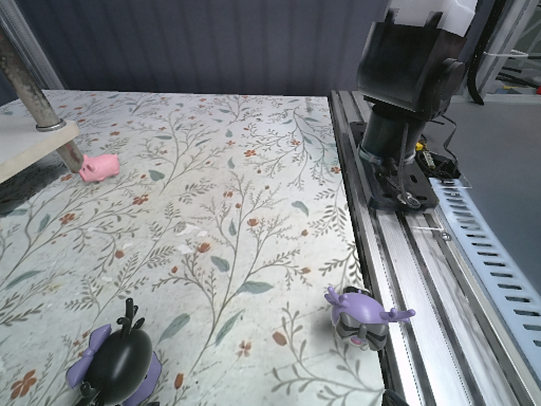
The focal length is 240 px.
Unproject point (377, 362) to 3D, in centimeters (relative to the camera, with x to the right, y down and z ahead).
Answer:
(7.3, 10.9, 16.2)

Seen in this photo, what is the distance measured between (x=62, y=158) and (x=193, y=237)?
22.1 cm

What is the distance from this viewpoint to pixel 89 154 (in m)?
0.36

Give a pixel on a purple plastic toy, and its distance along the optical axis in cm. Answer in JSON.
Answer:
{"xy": [371, 328], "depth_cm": 14.1}

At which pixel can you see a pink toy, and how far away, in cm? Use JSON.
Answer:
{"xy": [106, 162], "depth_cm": 30.4}

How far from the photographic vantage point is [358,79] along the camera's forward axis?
0.848ft

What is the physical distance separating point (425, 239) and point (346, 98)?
401 millimetres

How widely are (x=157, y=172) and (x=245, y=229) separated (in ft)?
0.55

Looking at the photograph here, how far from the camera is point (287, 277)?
0.21 meters

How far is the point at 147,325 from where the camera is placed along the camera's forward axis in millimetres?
181

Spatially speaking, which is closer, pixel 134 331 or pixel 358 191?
pixel 134 331

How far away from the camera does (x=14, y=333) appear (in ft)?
0.58

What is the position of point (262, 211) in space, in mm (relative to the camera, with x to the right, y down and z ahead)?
(-9, 10, 270)

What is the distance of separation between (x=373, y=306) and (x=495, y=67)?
590mm

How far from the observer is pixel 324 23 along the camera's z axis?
0.48 metres

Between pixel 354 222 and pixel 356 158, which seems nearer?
pixel 354 222

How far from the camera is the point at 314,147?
376 millimetres

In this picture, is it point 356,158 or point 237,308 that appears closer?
point 237,308

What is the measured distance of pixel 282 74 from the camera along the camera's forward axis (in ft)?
1.84
